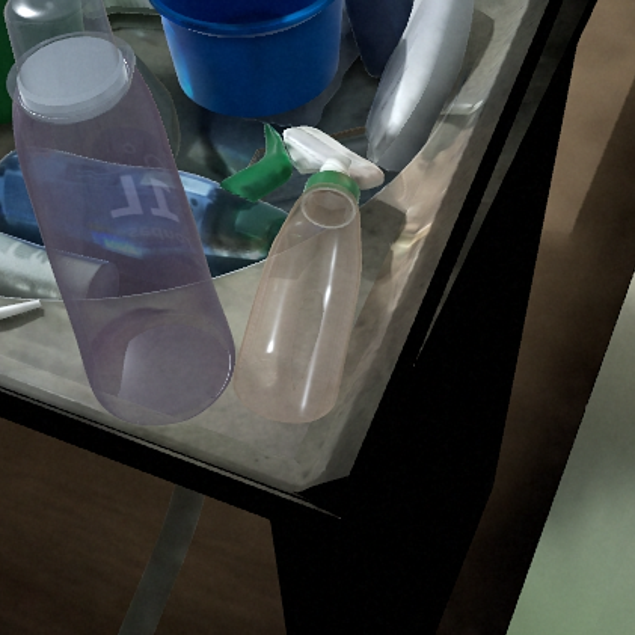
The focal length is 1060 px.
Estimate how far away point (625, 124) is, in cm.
194.0
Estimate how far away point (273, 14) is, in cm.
92.4
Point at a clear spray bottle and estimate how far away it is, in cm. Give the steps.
Pixel: (326, 243)
Opposite edges: (256, 290), (354, 314)
Span in the image = sqrt((354 - 256)**2 + (314 - 290)**2) = 101 px
True span ~ 5.9 cm
Distance = focal length * true span / span in the image = 1060 * 5.9 / 101 = 61.9 cm
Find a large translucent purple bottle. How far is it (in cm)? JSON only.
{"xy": [89, 183], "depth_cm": 48.3}
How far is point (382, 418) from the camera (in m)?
0.587
